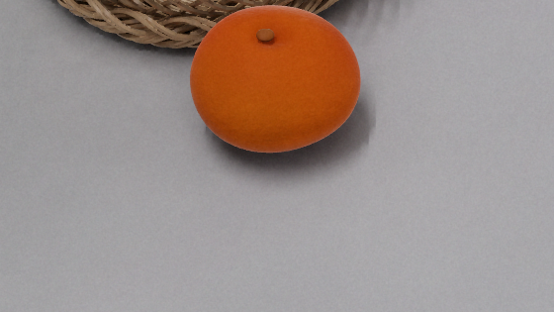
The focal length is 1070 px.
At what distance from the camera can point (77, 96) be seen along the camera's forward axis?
520mm

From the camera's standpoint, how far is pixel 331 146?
1.632 ft

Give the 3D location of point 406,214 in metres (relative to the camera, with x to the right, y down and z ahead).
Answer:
(0.056, 0.026, 0.471)

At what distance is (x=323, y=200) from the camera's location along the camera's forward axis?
477 mm

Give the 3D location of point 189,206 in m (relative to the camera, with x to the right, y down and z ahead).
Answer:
(-0.039, 0.022, 0.475)

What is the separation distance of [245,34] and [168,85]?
0.069 metres

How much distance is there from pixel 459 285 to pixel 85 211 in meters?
0.165

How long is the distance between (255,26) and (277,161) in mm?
63

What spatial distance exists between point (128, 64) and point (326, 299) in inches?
6.62

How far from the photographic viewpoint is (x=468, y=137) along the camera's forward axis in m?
0.500

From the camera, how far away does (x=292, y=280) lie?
1.473 ft

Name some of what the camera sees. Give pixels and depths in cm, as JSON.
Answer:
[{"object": "orange fruit", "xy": [235, 80], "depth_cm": 46.0}]

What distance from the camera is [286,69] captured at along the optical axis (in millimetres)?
459

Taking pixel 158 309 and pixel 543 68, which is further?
pixel 543 68

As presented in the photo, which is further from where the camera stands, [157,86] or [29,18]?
[29,18]

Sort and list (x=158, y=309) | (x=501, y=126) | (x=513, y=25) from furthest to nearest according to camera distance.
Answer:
(x=513, y=25)
(x=501, y=126)
(x=158, y=309)

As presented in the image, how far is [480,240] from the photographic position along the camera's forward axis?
0.462 meters

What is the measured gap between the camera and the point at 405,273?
17.75 inches
